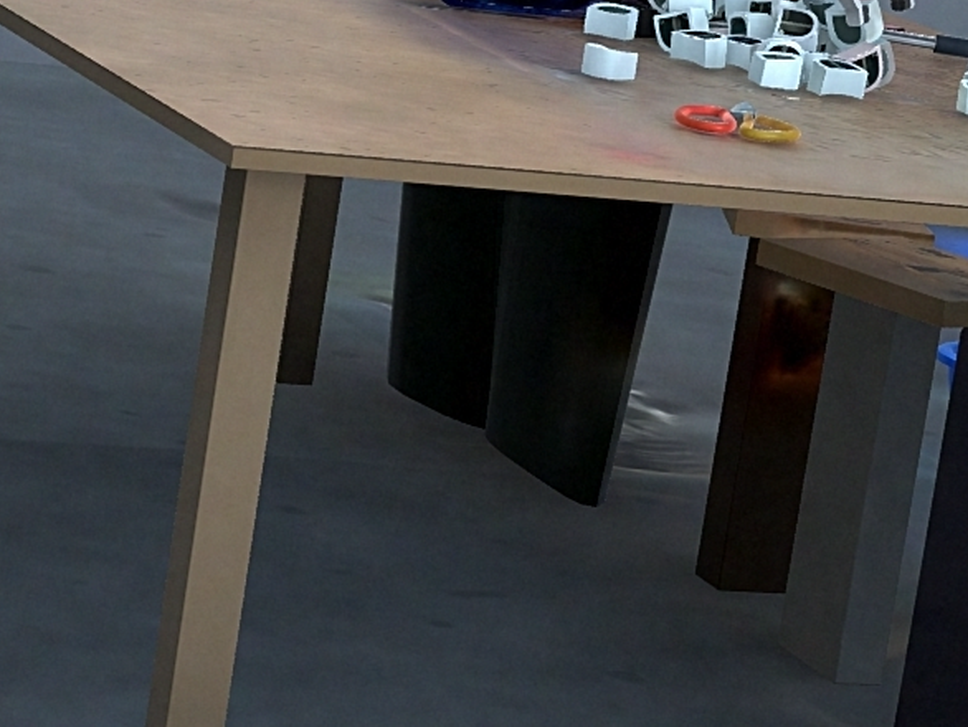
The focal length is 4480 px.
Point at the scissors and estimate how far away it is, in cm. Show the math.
Pixel: (729, 126)
Edges: (679, 108), (797, 128)
Apparent size = √((797 - 679)² + (128 - 108)²) = 120 px
Real size ≈ 10.4 cm
Distance = focal length · real size / apparent size = 4480 · 10.4 / 120 = 388.3 cm
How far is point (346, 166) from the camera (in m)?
3.468
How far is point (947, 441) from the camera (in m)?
4.666
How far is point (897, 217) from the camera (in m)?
3.662
